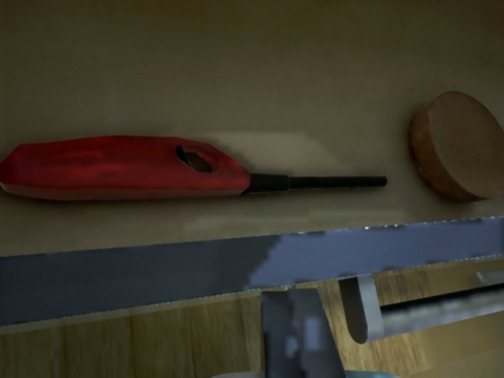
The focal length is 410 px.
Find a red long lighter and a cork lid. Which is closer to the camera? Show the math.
Red long lighter: pixel (72, 166), depth ≈ 22.8 cm
Cork lid: pixel (459, 150), depth ≈ 37.6 cm
Compare the depths: 22.8 < 37.6
Closer: red long lighter
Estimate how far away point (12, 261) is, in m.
0.121
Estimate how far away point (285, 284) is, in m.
0.157
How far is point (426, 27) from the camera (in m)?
0.470
